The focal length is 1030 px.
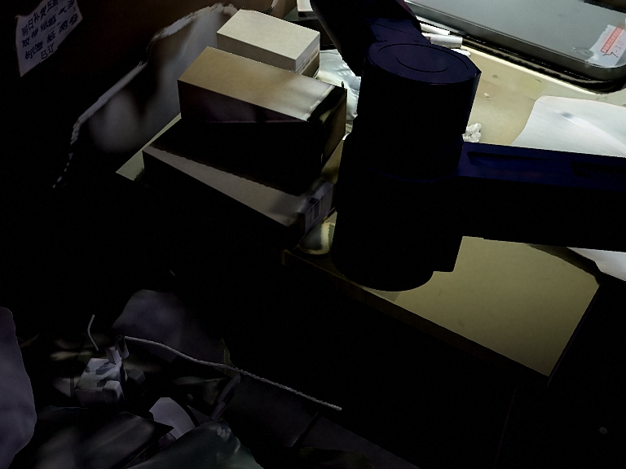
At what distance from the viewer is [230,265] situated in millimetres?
1359

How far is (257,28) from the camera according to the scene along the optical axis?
136.7cm

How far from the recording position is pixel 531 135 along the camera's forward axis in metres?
1.392

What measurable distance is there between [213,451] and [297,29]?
571mm

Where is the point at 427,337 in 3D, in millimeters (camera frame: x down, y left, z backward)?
(122, -136, -1224)

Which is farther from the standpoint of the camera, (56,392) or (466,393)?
(466,393)

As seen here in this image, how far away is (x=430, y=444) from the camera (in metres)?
1.372

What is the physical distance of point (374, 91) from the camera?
64.1 centimetres

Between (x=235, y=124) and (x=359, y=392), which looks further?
(x=359, y=392)

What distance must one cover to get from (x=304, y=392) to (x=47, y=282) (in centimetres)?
39.4

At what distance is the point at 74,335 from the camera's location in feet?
3.963

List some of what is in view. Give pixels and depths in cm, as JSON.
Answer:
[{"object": "power adapter", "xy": [108, 393], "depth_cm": 110.6}, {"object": "cardboard box", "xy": [230, 103], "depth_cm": 127.9}]

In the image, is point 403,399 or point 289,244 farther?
point 403,399

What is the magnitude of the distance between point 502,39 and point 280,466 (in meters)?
0.696

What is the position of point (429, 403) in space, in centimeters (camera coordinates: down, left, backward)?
(21.5, -14.8, -131.2)

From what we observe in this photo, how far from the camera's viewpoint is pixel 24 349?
46.98 inches

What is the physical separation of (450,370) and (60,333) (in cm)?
46.4

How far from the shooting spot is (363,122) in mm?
668
